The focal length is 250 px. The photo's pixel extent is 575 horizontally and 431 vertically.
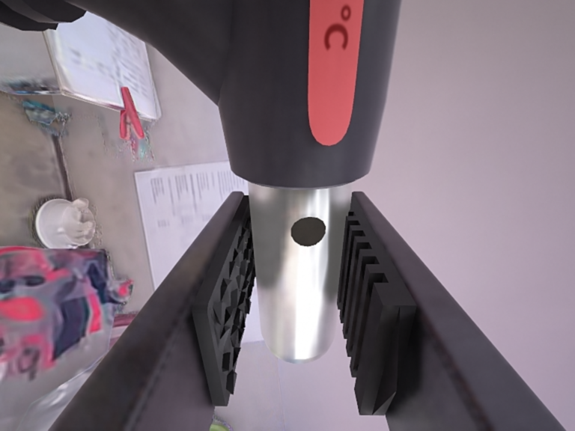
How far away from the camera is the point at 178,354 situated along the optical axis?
0.028 metres

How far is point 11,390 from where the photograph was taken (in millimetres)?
247

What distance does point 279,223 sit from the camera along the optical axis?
0.049 m

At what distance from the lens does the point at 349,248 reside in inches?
1.92

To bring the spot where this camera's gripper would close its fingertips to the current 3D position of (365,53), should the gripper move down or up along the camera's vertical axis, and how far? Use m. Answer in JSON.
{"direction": "up", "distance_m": 0.026}

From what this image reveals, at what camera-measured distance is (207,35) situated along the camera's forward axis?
0.113ft

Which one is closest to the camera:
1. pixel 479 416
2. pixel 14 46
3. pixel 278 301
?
pixel 479 416

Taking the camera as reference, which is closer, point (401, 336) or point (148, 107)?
point (401, 336)

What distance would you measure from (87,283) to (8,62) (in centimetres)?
25.6

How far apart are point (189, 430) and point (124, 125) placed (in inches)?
13.24

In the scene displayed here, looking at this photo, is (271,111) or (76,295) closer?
(271,111)

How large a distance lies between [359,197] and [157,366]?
5.0 cm

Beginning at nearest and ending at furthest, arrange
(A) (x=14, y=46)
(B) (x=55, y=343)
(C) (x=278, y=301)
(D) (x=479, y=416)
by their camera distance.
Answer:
(D) (x=479, y=416), (C) (x=278, y=301), (A) (x=14, y=46), (B) (x=55, y=343)

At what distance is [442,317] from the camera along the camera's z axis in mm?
29

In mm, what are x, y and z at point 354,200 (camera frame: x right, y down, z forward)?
(15, -3, 59)

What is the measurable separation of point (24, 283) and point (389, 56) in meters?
0.366

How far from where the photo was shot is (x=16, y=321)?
9.79 inches

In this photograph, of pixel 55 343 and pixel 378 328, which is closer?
pixel 378 328

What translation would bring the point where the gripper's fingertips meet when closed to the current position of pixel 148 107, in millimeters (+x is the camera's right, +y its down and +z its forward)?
(-190, -151, 274)

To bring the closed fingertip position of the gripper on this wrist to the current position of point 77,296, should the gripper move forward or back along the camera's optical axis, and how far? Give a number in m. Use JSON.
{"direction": "forward", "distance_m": 0.247}

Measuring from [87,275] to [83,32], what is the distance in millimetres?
279

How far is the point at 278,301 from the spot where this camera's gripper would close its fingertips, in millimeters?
20

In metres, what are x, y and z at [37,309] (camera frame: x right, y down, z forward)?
(-0.263, 0.098, 0.267)

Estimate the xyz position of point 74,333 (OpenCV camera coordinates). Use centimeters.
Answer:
(-26.6, 14.7, 31.8)

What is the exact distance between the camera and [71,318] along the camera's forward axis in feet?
1.026

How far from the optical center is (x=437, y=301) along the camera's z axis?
0.031m

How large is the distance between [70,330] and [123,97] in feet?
0.944
